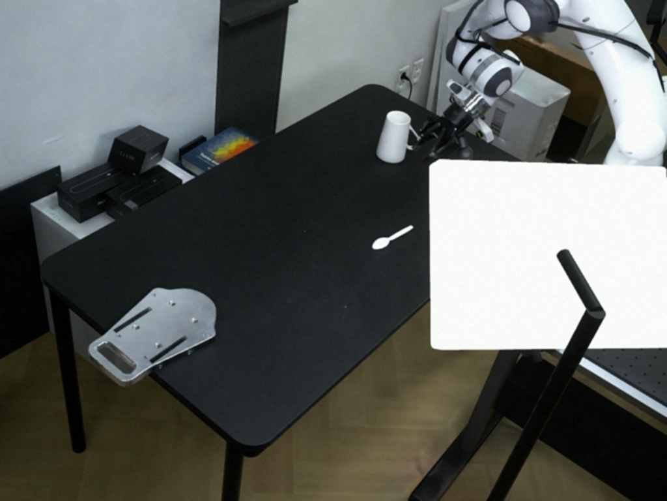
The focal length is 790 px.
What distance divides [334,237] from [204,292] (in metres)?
0.38

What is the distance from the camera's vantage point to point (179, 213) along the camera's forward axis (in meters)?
1.98

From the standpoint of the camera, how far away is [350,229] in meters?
2.02

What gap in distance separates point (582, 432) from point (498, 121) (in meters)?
1.54

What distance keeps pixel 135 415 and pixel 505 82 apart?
1.45 m

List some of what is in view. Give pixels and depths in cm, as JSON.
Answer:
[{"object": "white mug", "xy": [393, 154], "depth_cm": 224.4}, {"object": "metal mounting plate", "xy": [159, 333], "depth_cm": 165.8}, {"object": "black box", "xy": [130, 148], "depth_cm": 224.4}]

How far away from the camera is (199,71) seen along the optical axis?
8.243 feet

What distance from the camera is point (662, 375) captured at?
1.58m

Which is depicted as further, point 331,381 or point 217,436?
point 217,436

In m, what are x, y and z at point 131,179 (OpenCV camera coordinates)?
(-0.576, -0.202, 2.246)

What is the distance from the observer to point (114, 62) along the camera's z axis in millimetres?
2225

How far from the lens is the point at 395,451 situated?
2436mm

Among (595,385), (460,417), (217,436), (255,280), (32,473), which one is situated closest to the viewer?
(255,280)

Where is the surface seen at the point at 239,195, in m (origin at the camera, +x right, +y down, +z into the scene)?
(-0.247, -0.144, 2.061)

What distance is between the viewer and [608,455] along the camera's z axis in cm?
213.7

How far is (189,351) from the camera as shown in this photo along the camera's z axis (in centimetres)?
164.8

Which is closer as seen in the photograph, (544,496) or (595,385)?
(544,496)

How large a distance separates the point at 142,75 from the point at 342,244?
855mm
